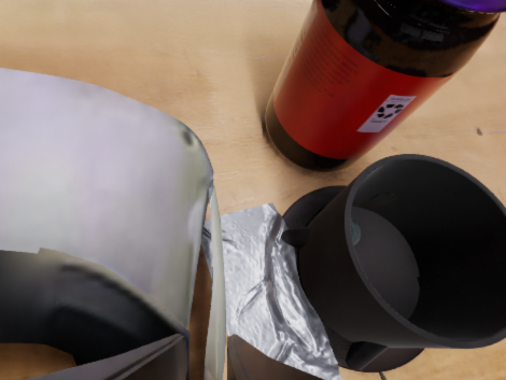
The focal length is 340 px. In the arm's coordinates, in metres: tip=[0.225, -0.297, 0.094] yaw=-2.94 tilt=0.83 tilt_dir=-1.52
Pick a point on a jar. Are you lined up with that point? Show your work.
Jar: at (317, 98)
Going straight down, the gripper lands at: (190, 339)
Offset right in the picture ≈ 0.051 m
Offset up in the picture ≈ 0.105 m
Picture right, in the arm's axes = (cos(yaw), sin(yaw)) = (cos(-2.94), sin(-2.94)) = (-0.980, -0.200)
Picture up, in the arm's axes = (-sin(yaw), cos(yaw)) = (0.200, -0.980)
Move = offset right × picture right + offset up × picture up = 0.051 × (-0.980, -0.200) + 0.105 × (0.200, -0.980) = (-0.029, -0.113) m
New position = tip + move = (0.225, -0.297) + (-0.029, -0.113) = (0.196, -0.410) m
Length of the move = √((-0.029)² + (-0.113)²) = 0.117 m
Lined up (within 0.02 m)? 0.117 ≥ 0.02, so no
